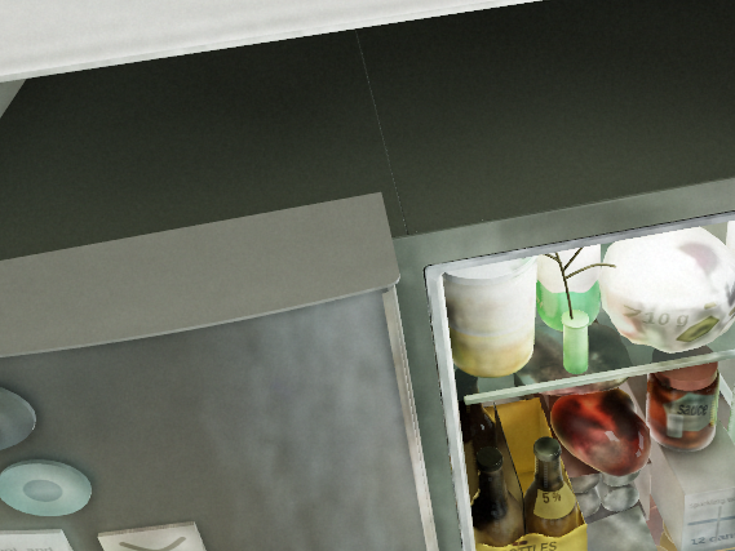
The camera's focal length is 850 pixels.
| estimated depth of the pale teal magnet at <57, 492> | 0.53 meters |
| distance from camera to the light grey carton at <718, 484> | 0.98 meters |
| distance between the pale teal magnet at <57, 492> and the light grey carton at <718, 484> | 0.75 meters |
| distance between the surface at <265, 509> and the oval triangle magnet at <7, 416> | 0.17 meters |
| sensor-to-oval triangle magnet at <7, 416> distance | 0.49 meters |
| camera-to-surface at <265, 509> distance | 0.56 meters |
